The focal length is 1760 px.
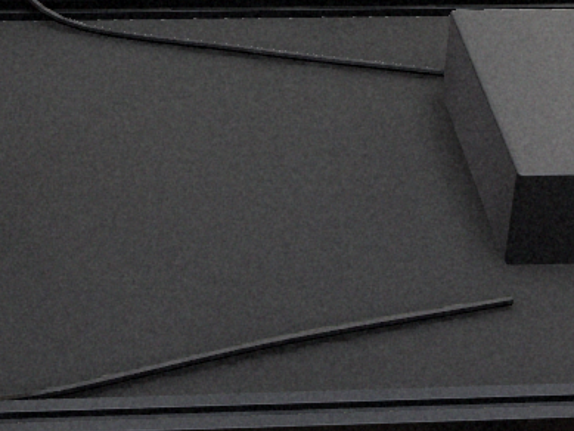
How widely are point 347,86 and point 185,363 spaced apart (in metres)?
0.370

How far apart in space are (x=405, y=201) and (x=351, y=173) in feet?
0.160

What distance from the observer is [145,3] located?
55.69 inches

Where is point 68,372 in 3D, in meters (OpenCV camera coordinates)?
(-0.127, 0.092, 1.026)

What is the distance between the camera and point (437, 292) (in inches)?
43.73

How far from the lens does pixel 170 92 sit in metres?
1.312

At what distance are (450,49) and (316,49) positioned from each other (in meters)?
0.132

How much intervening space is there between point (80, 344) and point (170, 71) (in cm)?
34.7

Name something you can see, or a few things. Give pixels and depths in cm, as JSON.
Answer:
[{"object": "black cable", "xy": [366, 323], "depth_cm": 106.7}]

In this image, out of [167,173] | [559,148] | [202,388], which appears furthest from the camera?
[167,173]

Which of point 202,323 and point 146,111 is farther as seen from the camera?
point 146,111

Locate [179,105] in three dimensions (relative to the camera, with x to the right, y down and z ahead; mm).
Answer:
(-79, -81, 1296)

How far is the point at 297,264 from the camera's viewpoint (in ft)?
3.706

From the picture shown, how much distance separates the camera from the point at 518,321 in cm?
109.0

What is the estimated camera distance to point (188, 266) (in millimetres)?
1123

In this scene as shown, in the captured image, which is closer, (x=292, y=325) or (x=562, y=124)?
(x=292, y=325)

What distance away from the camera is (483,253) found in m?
1.151

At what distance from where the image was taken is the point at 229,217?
1.172 m
